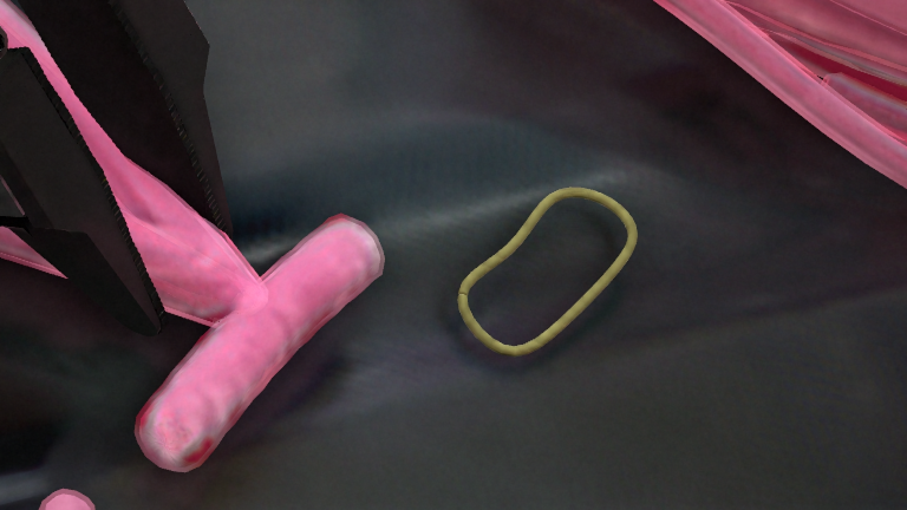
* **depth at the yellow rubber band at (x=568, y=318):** 24 inches.
